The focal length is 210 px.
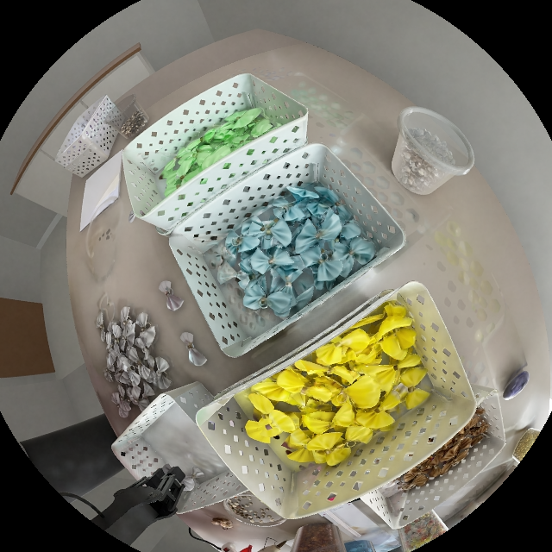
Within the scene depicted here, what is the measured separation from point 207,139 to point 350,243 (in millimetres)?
212

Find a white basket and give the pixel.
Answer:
(485,390)

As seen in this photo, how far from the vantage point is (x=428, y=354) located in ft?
0.461

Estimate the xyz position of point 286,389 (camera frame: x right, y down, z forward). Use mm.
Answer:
(9, 91, 153)

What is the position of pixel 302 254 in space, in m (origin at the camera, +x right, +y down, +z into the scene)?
(0.026, -0.022, 0.210)

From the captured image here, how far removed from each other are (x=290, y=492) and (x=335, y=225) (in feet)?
0.892

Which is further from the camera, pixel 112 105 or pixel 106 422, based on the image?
pixel 112 105

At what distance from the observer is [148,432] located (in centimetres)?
21.5

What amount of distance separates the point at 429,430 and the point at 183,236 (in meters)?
0.293

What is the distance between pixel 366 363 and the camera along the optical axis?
15.1 centimetres

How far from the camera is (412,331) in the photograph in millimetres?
145

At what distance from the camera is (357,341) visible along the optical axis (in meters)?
0.148

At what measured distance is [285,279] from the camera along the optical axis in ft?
0.696

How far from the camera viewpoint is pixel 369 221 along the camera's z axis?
0.192 metres

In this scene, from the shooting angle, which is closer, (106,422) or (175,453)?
(175,453)

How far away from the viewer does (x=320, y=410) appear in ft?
0.513

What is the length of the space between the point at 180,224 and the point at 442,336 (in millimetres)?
237

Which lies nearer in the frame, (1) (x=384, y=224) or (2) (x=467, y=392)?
(2) (x=467, y=392)
